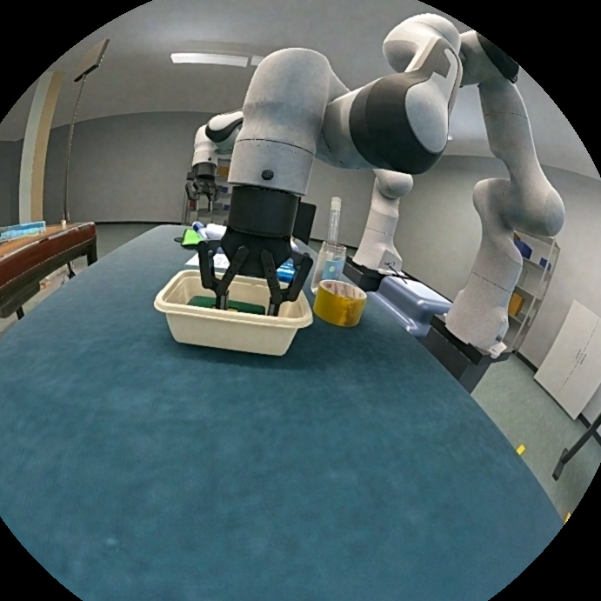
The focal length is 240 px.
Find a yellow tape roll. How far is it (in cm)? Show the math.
Pixel: (336, 298)
Edge pixels: (316, 295), (362, 311)
Size in the image = √((362 - 316)² + (311 - 295)²) = 49 px
Physical size ≈ 8.6 cm
Distance = focal length · physical size / size in the image = 240 · 8.6 / 49 = 42.1 cm
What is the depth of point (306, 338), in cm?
34.6
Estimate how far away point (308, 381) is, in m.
0.265
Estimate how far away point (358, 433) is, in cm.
20.7
